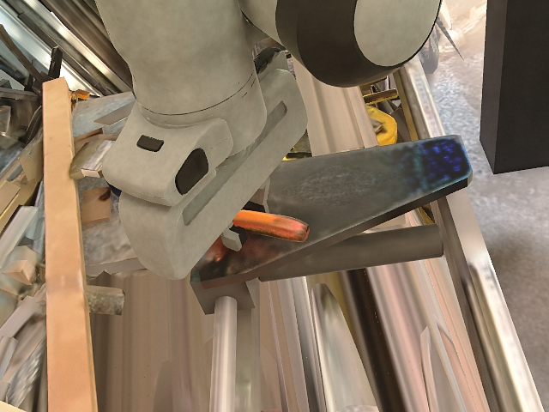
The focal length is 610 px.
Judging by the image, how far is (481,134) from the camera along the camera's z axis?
1.62 meters

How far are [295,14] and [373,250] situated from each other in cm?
32.9

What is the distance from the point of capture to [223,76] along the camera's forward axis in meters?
0.40

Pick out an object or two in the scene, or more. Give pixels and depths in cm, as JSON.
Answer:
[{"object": "brown wood scrap", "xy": [93, 210], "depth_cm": 85.9}, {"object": "long grey metal bar", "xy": [502, 378], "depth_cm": 49.4}, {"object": "long wooden strip", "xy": [59, 253], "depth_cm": 77.9}]

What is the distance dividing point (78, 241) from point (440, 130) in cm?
47.6

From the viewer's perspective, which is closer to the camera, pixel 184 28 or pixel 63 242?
pixel 184 28

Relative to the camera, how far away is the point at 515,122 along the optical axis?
1.44 m

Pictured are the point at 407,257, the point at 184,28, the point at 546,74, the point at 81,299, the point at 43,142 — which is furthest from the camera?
the point at 546,74

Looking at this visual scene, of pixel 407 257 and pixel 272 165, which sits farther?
pixel 407 257

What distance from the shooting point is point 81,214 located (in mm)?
859

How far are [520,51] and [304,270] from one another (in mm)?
933

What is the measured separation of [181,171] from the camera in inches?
15.87

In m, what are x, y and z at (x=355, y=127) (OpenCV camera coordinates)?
(0.092, -0.089, 0.688)

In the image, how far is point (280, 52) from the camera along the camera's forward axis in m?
0.51

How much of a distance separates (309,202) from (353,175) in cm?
5.3

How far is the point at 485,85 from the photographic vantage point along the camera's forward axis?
1.50 metres

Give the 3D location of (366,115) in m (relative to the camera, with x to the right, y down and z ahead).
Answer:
(0.112, -0.110, 0.738)

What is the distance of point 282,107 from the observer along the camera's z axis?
20.38 inches
